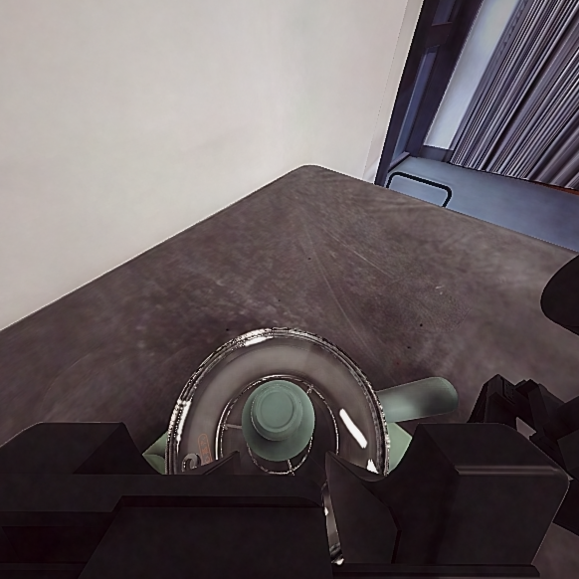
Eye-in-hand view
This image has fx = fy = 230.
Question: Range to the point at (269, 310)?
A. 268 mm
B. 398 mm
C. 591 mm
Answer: B

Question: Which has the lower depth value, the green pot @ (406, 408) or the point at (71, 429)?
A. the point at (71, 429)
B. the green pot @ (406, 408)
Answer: A

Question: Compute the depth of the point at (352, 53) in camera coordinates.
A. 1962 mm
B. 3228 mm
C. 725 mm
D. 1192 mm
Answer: C

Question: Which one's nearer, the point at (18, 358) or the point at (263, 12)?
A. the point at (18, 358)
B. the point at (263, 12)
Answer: A

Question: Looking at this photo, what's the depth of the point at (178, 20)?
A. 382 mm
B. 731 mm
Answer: A

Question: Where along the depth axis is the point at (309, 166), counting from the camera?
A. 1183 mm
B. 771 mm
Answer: B

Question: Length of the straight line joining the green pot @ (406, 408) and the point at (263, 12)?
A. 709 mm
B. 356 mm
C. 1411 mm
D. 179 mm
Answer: A

